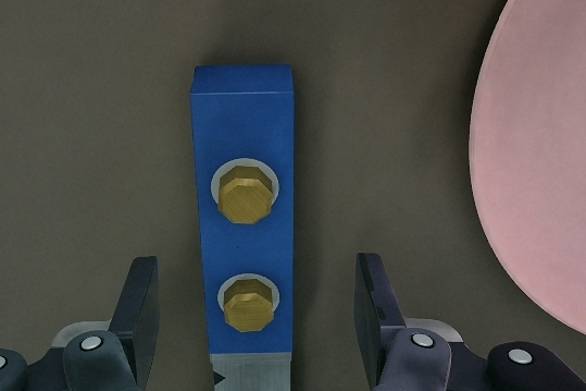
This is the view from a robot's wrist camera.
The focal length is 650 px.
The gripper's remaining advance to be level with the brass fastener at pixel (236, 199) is 0.6 inches.
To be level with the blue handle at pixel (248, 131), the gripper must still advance 0.8 inches.
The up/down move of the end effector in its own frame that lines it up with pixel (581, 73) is 2.0 inches up.
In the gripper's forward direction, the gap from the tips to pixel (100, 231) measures 2.1 inches.
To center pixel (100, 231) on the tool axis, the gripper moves 2.2 inches to the left and 0.4 inches down.
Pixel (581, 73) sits 4.7 inches from the gripper's fingertips.
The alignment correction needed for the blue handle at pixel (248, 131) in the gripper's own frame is 0.1 inches to the left and 1.5 inches up.
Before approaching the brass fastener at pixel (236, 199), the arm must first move 0.2 inches to the left and 0.7 inches up.
